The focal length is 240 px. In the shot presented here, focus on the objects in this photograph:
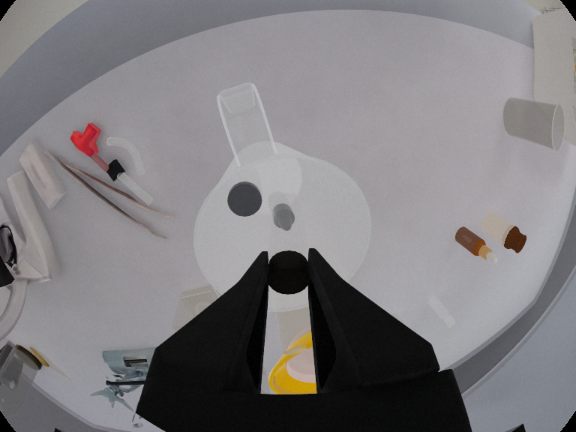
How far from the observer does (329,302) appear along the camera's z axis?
0.215 feet

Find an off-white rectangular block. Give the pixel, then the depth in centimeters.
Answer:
(52,193), 17.9 centimeters

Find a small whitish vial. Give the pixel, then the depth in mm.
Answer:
(433, 301), 366 mm

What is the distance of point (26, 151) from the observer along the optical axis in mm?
149

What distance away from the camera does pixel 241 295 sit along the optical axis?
71mm

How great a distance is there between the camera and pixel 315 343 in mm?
89

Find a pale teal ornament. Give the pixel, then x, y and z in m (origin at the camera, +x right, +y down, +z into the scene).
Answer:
[115, 361], at (-0.310, 0.261, 0.296)

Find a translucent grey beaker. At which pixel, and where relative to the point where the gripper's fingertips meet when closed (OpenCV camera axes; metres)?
[535,124], offset (0.348, -0.151, 0.073)

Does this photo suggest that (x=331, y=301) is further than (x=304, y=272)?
No

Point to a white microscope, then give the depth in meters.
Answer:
(34, 255), 0.187 meters

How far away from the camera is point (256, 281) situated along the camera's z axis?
0.266 feet

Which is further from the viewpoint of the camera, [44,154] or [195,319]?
[44,154]

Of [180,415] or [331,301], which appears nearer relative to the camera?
[180,415]

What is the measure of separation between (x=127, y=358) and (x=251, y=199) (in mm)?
385

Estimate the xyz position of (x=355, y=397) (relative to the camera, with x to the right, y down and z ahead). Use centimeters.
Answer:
(1.3, 3.5, 3.6)

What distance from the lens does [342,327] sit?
0.052 m

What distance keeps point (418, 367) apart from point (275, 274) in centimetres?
7.3

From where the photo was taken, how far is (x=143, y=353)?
0.305 meters

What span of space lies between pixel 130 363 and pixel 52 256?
0.722 feet

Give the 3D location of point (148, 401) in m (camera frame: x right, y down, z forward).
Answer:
(-0.028, 0.037, 0.032)

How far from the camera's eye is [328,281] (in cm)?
7.6
